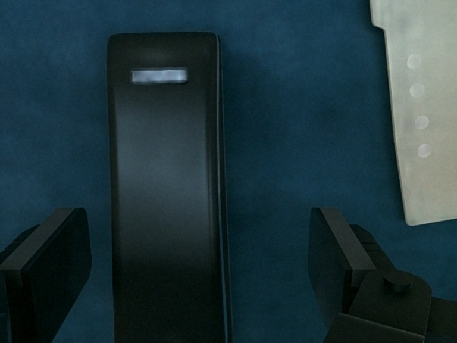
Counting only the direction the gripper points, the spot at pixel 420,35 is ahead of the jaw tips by 0.8 inches.
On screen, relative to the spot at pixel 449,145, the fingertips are lower.
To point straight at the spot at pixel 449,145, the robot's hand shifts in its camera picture up.
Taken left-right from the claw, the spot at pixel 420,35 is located 2.6 inches to the right.
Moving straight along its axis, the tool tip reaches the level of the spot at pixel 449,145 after 0.8 inches.
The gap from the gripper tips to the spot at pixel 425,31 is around 3.5 inches.
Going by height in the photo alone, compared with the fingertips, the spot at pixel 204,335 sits lower.
